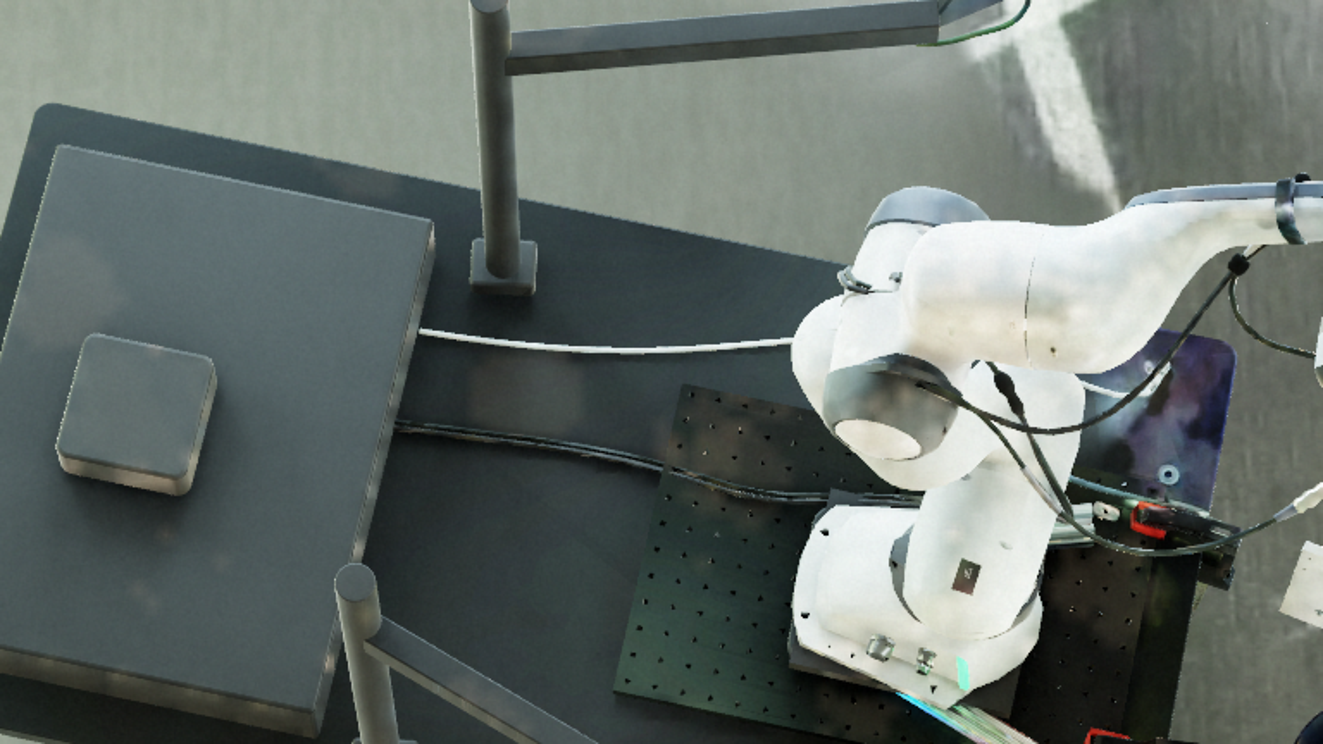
The small grey block has a depth from the camera of 4.33 m.
The width of the small grey block is 0.12 m.
